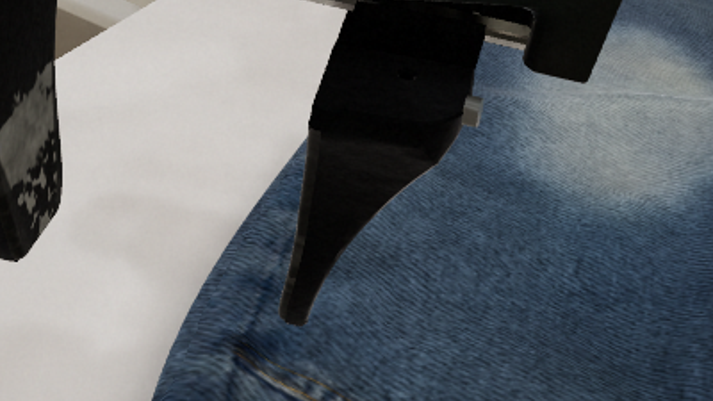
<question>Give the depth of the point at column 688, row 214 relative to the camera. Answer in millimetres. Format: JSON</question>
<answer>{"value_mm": 323}</answer>
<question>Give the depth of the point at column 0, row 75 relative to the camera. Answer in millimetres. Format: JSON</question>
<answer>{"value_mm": 161}</answer>
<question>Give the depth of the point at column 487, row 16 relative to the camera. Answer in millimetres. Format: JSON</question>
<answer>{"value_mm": 144}</answer>
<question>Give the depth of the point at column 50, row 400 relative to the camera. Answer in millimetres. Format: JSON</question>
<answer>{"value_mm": 234}</answer>
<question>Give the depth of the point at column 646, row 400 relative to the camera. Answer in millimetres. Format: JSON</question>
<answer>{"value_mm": 248}</answer>
